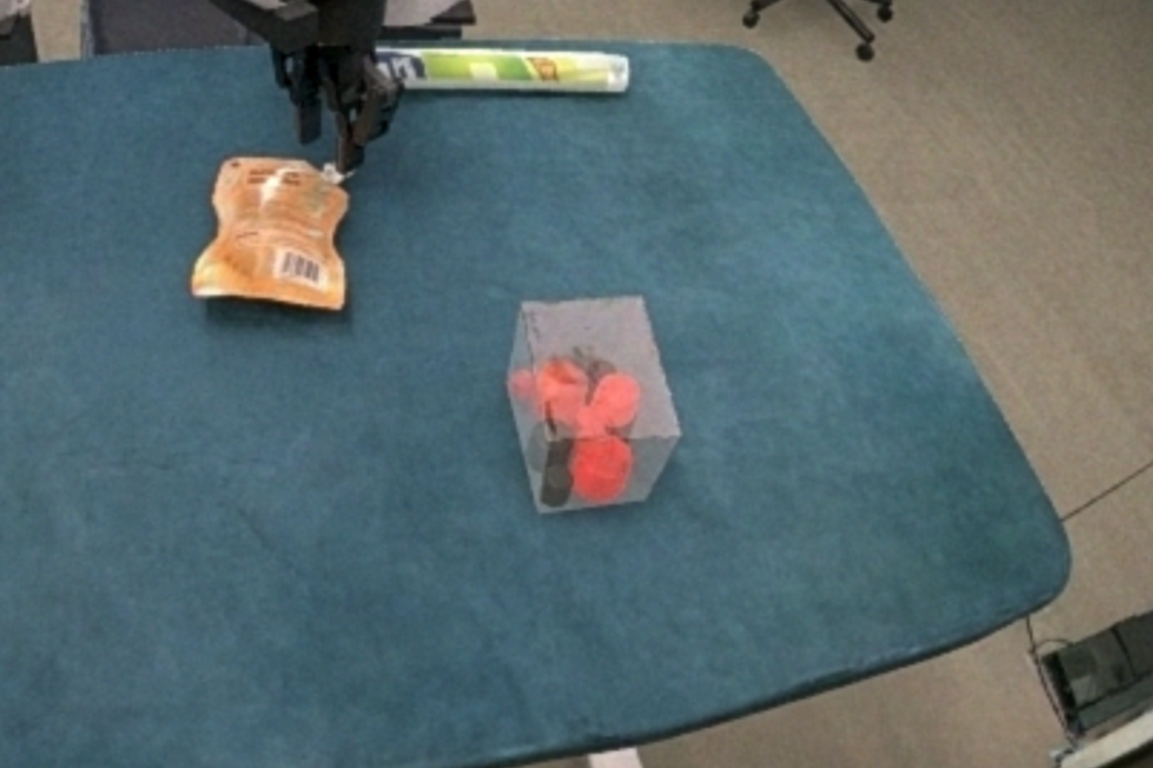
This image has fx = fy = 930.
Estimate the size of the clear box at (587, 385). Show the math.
Physical size ≈ 13.0 cm
Endpoints: (567, 301), (616, 504)
Size in pixels = sqrt((616 - 567)^2 + (504 - 301)^2) = 209 px
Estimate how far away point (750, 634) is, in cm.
52.3
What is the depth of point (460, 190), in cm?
76.1
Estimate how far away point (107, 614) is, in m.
0.469
